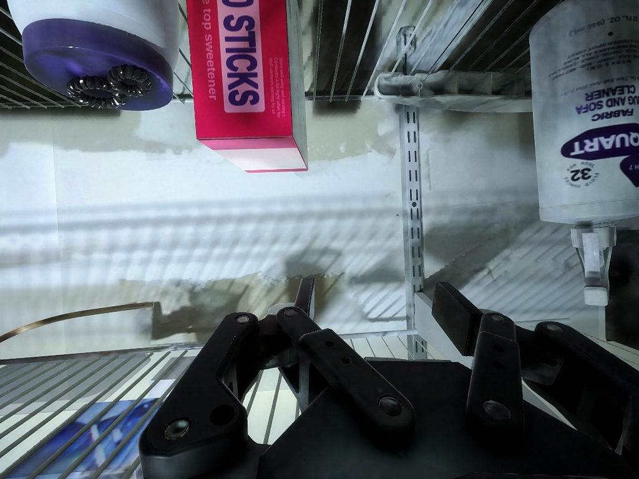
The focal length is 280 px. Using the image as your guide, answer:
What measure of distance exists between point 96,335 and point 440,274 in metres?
0.59

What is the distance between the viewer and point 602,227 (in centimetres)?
26.8

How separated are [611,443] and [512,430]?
0.177ft

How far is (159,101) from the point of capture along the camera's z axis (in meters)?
0.25

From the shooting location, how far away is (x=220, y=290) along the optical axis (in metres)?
0.48

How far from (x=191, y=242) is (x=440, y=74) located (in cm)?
45.0

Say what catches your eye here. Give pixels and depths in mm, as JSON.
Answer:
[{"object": "ribbed plastic strip", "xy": [463, 98], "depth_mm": 388}]

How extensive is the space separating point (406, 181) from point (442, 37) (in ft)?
0.64

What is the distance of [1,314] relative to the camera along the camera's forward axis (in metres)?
0.46

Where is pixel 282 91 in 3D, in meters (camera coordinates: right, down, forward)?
(-0.024, -0.096, 0.183)

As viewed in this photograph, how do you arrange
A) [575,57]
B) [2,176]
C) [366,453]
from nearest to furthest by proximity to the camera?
[366,453]
[575,57]
[2,176]

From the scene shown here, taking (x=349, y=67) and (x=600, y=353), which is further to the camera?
(x=349, y=67)

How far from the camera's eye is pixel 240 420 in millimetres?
67

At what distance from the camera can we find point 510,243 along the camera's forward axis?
49.6 centimetres

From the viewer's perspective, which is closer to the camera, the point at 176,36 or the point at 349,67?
the point at 176,36

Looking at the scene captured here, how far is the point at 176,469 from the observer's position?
6.0cm

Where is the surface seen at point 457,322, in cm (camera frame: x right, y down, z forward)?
(6.5, 3.9, 13.3)

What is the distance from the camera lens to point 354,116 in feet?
1.58
